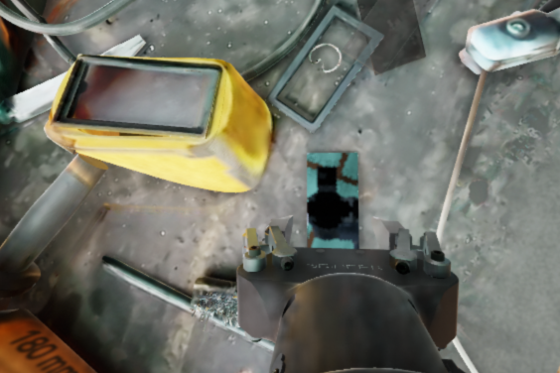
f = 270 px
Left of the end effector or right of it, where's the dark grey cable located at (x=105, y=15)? Left
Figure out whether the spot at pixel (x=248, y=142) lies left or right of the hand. Left
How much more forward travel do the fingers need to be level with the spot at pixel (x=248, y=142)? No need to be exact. 0.01 m
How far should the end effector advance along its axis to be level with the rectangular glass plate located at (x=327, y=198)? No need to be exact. 0.04 m
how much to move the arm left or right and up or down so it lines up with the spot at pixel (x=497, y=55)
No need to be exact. Right by 0.14 m / up by 0.14 m
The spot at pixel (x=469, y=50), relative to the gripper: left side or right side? Right
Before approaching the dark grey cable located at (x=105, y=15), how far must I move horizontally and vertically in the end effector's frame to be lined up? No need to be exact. Left by 0.21 m / up by 0.19 m
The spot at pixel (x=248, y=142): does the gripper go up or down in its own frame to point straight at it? Up
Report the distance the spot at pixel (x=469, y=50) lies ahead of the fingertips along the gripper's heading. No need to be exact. 0.04 m
